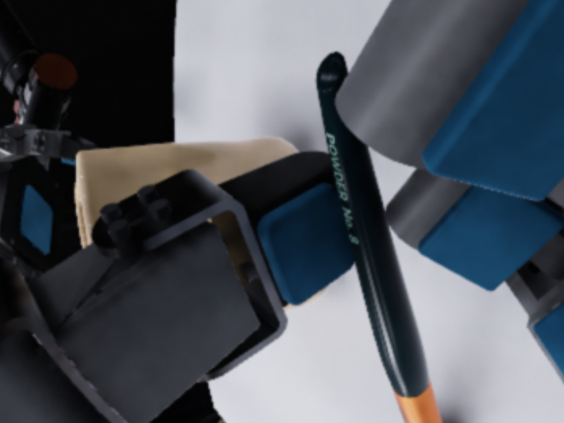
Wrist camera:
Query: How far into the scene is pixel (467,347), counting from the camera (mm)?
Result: 151 mm
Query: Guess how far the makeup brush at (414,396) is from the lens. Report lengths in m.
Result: 0.125 m
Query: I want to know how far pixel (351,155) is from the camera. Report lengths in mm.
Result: 77 mm
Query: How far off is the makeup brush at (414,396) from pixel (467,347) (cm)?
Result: 4.0 cm
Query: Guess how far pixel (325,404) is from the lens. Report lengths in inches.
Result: 10.3 in
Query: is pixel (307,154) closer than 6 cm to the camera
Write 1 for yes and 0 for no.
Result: 0
